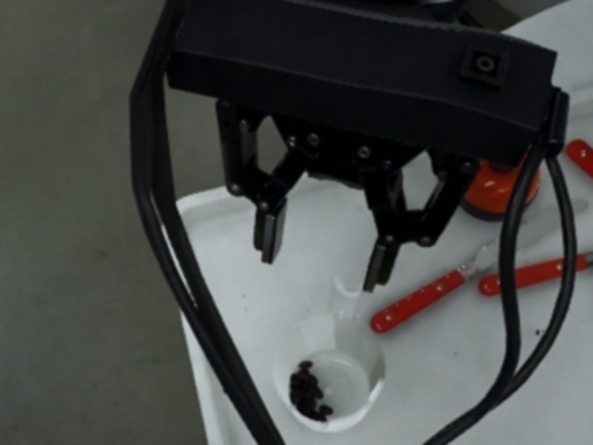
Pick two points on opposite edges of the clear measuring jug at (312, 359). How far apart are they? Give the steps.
True size: about 8.0 cm
Opposite edges: (271, 372), (378, 341)
Size in pixels = sqrt((378 - 271)^2 + (372 - 341)^2) = 111 px
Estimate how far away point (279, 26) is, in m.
0.254
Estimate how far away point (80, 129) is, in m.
1.586
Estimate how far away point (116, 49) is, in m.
1.641
